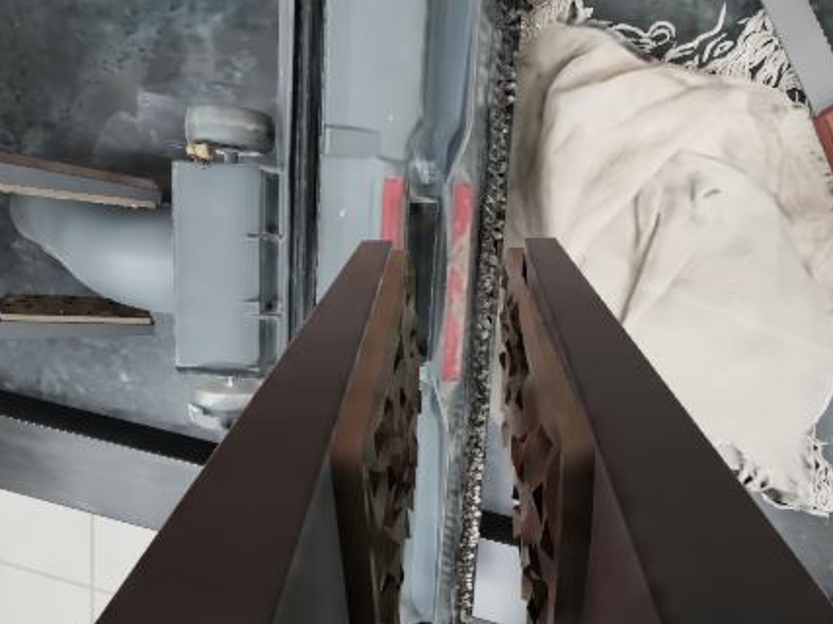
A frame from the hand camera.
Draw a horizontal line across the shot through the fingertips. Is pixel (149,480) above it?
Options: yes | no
no

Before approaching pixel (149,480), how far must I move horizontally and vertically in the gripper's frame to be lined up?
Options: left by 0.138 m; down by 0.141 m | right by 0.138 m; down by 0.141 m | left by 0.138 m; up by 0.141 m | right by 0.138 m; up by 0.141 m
left by 0.138 m; down by 0.141 m

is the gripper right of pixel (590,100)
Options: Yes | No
No

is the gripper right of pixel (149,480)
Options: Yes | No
Yes

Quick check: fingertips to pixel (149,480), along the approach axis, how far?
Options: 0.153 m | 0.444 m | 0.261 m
0.153 m

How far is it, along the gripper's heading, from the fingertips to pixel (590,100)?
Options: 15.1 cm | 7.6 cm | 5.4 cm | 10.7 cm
15.1 cm

